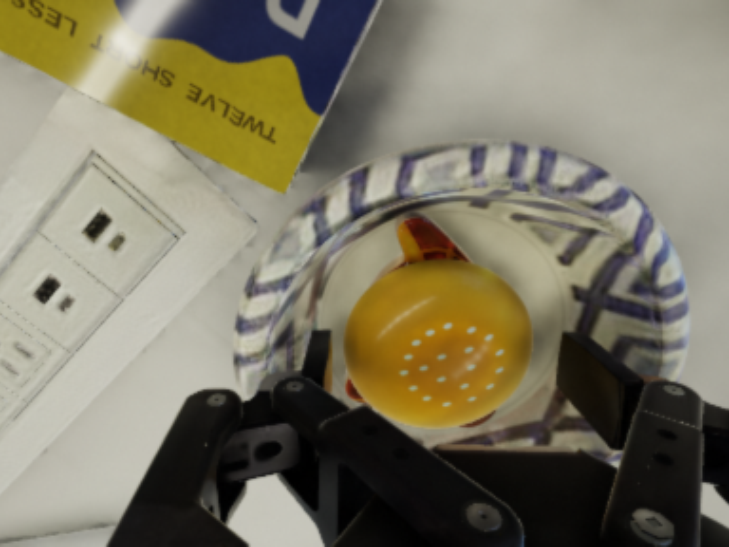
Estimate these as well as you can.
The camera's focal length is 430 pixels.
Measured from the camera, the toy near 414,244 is 15.4 centimeters away.
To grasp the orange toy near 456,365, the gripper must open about 6.8 centimeters.
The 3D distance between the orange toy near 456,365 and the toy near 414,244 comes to 4.5 centimeters.
